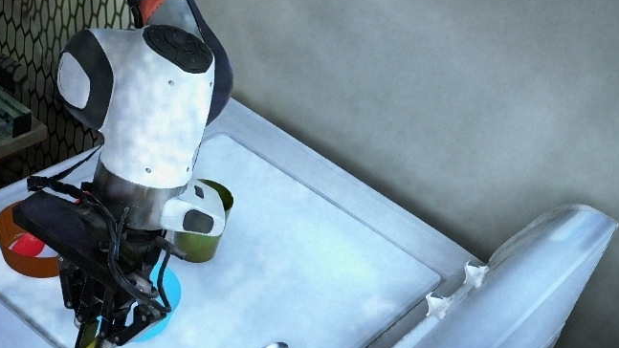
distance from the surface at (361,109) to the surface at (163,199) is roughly 0.75 meters
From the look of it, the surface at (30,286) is 1.26 meters from the camera.
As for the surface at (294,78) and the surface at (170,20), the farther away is the surface at (294,78).
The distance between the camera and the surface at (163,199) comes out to 0.94 meters.
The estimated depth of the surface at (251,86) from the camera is 1.78 meters.
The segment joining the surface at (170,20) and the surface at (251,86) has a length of 0.72 meters.
